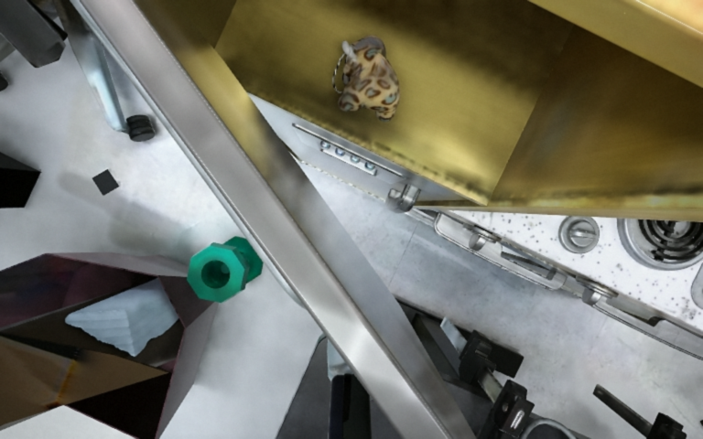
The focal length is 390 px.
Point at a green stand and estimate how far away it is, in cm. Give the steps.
Location: (226, 273)
Endpoints: (208, 246), (239, 292)
Apparent span = √((239 - 208)² + (292 - 246)²) = 55 px
Real span ≈ 12.4 cm
Depth = focal length · real span / apparent span = 390 · 12.4 / 55 = 87.9 cm
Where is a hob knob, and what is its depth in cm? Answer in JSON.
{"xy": [578, 231], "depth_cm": 49.3}
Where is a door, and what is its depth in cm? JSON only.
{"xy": [213, 148], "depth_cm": 7.7}
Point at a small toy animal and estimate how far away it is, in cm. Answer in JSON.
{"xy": [376, 92], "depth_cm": 27.8}
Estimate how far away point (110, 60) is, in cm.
103.8
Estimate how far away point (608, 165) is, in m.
0.191
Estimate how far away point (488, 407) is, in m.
0.378
